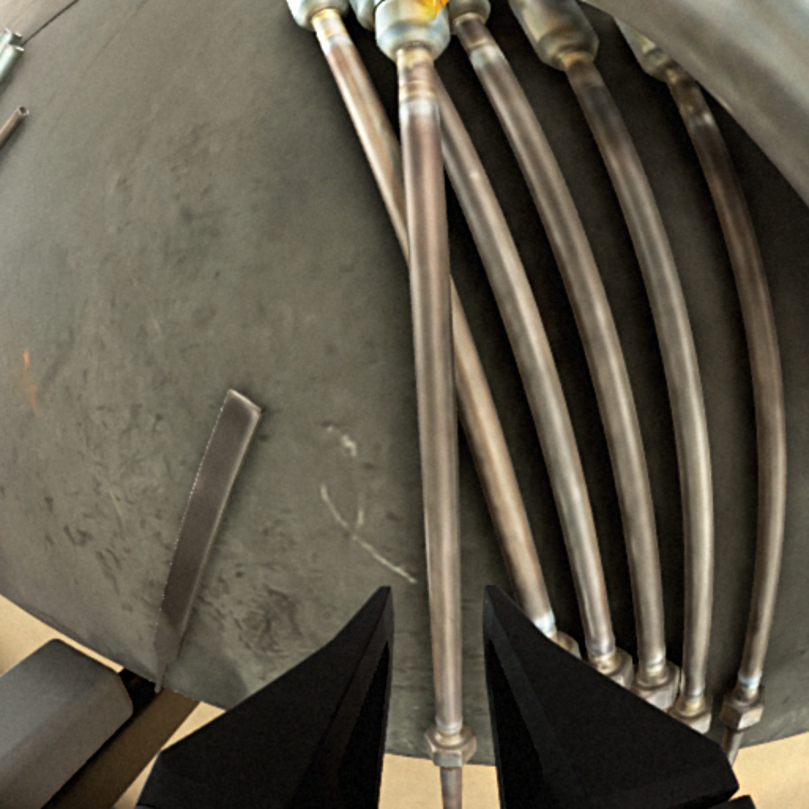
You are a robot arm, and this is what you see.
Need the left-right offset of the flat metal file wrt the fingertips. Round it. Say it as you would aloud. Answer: Left eleven centimetres.
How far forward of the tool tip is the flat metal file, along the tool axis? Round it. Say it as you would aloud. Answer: Eight centimetres.
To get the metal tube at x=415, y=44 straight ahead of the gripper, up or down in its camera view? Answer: Up.
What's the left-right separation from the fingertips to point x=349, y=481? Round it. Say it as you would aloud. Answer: Left four centimetres.
